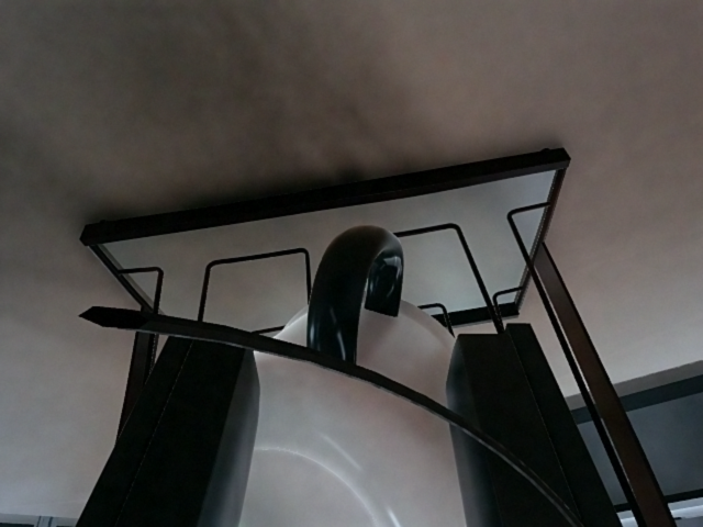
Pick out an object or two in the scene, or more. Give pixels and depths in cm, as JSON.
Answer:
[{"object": "cup rack", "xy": [235, 282], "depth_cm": 24.5}]

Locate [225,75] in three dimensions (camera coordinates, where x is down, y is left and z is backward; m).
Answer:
(-0.068, 0.045, -0.153)

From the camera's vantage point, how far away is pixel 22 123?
6.25 inches

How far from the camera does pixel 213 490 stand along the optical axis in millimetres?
62

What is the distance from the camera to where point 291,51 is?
0.149 meters

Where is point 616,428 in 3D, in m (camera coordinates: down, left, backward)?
(0.070, -0.113, -0.181)

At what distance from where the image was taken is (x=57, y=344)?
0.913ft

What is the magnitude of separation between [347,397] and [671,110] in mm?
192

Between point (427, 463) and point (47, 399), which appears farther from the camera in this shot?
point (47, 399)

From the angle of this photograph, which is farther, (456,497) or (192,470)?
(456,497)

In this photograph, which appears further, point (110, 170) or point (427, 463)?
point (110, 170)

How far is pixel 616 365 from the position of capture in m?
0.414

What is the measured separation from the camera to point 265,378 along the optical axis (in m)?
0.107

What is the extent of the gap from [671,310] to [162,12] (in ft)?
1.279

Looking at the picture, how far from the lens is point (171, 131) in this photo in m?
0.168

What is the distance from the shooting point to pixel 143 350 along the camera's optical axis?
0.760 feet

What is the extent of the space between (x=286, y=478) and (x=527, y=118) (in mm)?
166

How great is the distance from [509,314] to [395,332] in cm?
16.9
